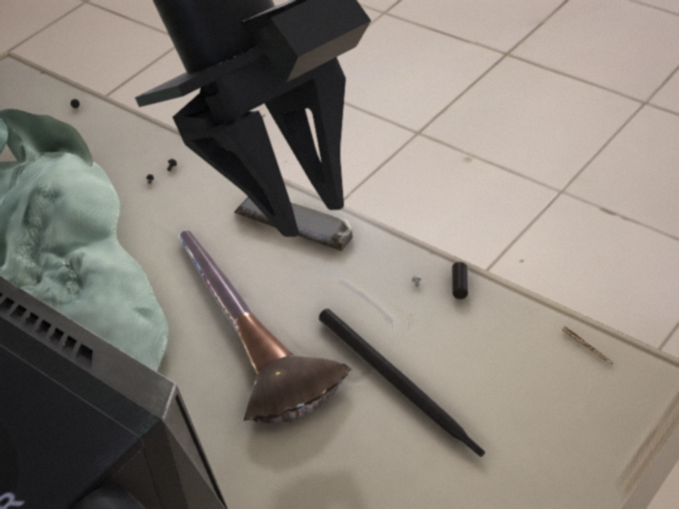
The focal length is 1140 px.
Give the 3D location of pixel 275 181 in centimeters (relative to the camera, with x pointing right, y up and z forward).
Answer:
(-3.3, 3.8, 59.0)

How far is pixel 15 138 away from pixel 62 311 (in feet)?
0.597

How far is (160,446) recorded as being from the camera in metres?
0.396

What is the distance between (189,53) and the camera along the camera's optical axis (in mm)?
582

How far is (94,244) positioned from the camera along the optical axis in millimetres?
716

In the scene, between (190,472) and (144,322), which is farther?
(144,322)

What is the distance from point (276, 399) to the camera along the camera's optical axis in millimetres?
622

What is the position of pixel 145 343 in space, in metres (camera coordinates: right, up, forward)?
(-0.114, -0.052, 0.666)

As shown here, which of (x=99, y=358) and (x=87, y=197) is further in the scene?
(x=87, y=197)

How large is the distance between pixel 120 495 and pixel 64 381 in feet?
0.168

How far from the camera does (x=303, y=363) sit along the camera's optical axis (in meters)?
0.637

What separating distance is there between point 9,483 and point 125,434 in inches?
1.59

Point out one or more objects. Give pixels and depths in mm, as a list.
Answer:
- fan-shaped brush [278,373]: 634 mm
- grey rectangular bar [326,234]: 732 mm
- small black cap [461,291]: 689 mm

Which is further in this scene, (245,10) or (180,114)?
(180,114)

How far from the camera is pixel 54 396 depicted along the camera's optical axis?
40.1 centimetres

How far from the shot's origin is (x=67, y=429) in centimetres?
39.0

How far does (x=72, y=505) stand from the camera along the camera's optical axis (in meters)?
0.368

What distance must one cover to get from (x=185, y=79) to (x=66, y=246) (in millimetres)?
186
